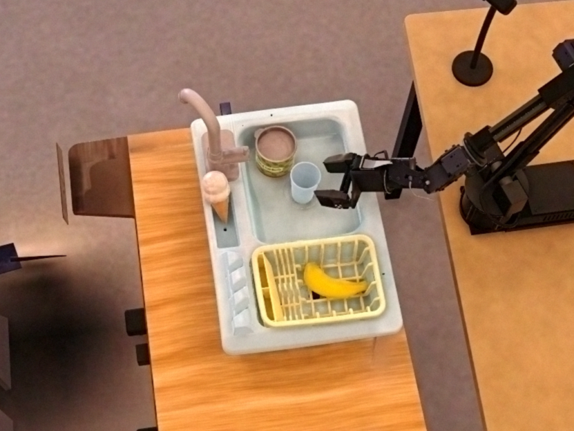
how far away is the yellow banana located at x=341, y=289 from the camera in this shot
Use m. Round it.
1.5 m.
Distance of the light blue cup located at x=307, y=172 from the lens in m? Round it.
1.6 m.
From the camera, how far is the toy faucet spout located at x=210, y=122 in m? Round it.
1.5 m.
